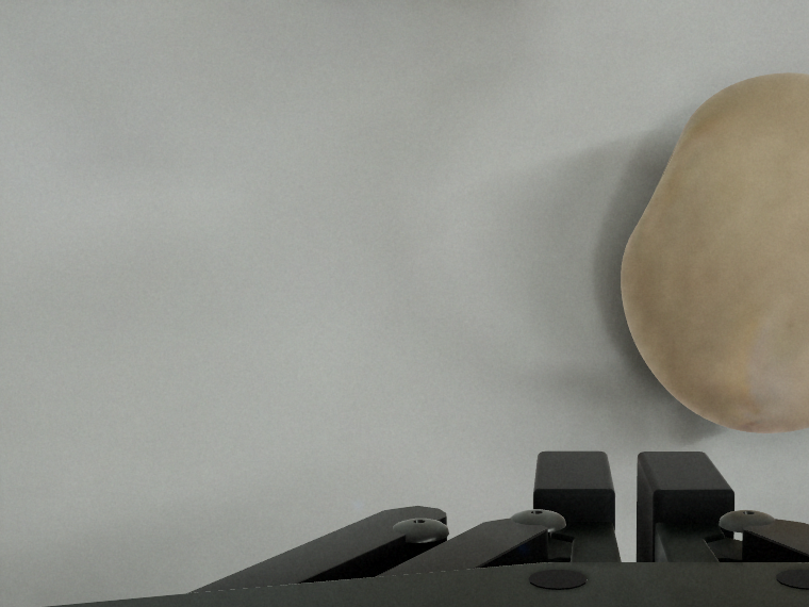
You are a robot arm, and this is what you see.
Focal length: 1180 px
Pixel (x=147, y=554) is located 0.107 m from the end effector's fingertips.
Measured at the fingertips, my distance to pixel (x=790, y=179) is 0.075 m.
